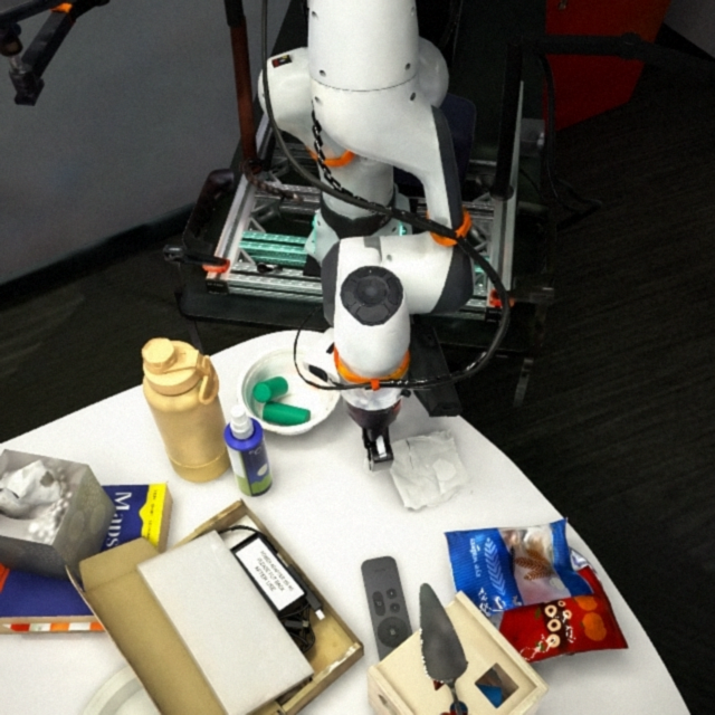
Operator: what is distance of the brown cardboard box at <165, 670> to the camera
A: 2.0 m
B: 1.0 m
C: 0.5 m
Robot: B
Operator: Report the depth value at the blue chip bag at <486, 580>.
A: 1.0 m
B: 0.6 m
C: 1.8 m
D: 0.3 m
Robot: A
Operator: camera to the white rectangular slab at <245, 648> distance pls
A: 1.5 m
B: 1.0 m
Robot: B
